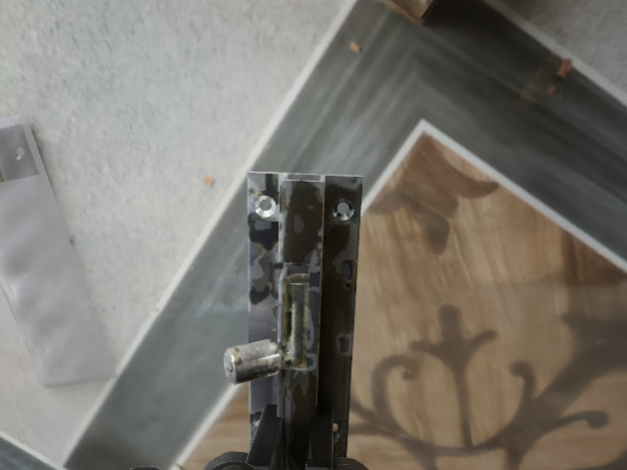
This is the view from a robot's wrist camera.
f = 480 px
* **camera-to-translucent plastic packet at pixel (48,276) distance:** 8.4 in
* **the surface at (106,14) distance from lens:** 7.6 in
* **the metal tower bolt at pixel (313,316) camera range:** 5.4 in
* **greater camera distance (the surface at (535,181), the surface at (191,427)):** the surface at (191,427)
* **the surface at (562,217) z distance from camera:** 7.8 in
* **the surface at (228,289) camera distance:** 8.6 in
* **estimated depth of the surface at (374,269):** 8.3 in
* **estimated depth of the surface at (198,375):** 9.1 in
